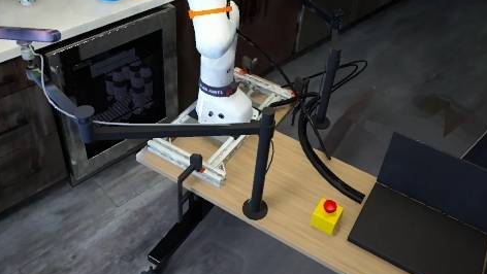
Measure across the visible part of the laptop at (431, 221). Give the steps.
Real span ≈ 34.0 cm
Endpoints: (409, 273), (459, 157)
Span in pixels = sqrt((459 - 409)^2 + (273 - 157)^2) = 126 px
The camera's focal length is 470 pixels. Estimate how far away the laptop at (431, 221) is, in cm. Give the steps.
Depth = focal length * real span / span in pixels = 470 * 34.0 / 126 = 126.8 cm
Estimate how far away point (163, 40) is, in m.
2.190
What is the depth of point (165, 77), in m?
2.323
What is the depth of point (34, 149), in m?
2.021
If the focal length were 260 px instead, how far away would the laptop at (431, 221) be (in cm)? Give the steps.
Depth = focal length * real span / span in pixels = 260 * 34.0 / 126 = 70.2 cm
